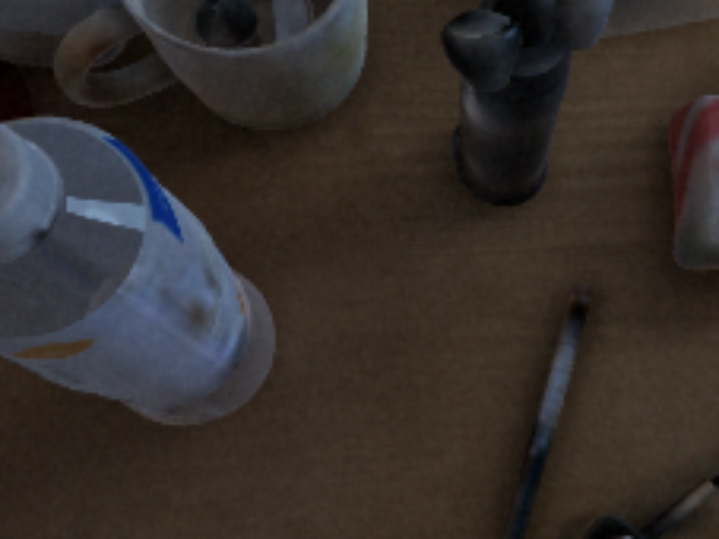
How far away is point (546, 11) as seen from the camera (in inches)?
11.45

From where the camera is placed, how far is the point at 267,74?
0.384 metres

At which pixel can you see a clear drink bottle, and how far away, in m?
[112, 274], 0.258 m

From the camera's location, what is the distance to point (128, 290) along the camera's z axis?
26.1cm

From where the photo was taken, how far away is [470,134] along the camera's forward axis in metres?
0.376

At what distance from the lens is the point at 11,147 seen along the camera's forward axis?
23.1 cm

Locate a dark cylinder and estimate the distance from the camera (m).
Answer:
(511, 172), 0.388 m

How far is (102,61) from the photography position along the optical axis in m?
0.452

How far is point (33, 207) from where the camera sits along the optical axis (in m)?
0.234

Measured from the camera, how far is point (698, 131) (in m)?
0.400
